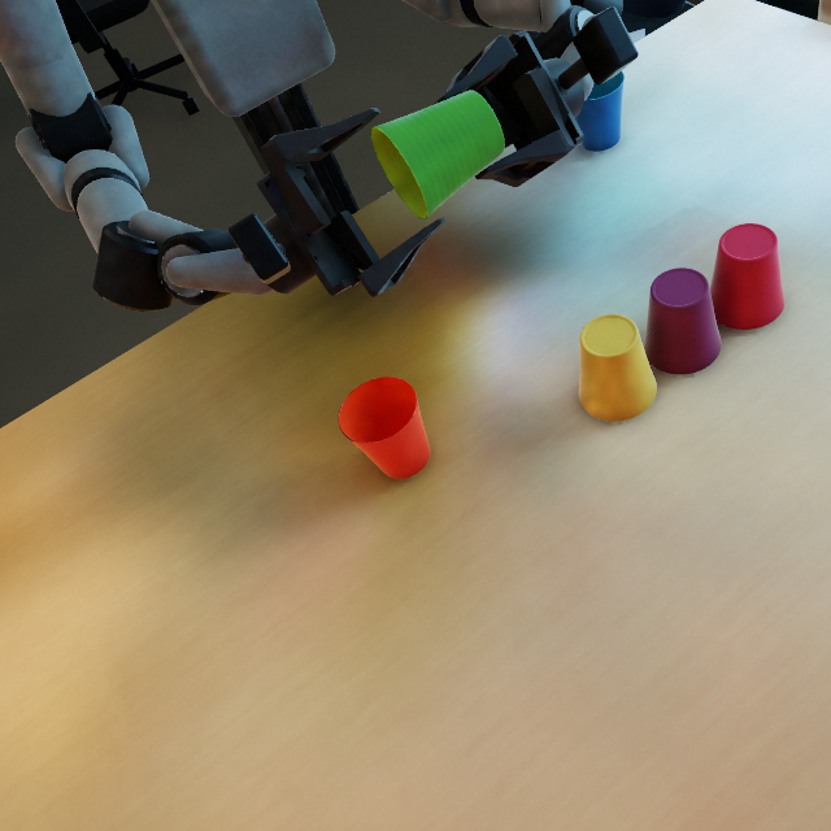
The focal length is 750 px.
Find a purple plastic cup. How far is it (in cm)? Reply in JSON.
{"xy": [681, 321], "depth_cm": 68.7}
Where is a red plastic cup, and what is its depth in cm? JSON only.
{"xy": [404, 442], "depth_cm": 68.5}
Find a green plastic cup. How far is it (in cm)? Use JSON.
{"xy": [465, 134], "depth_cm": 55.4}
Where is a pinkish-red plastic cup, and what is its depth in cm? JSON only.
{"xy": [743, 283], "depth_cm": 71.1}
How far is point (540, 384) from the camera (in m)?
0.77
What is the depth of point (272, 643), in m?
0.67
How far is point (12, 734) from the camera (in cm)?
67.1
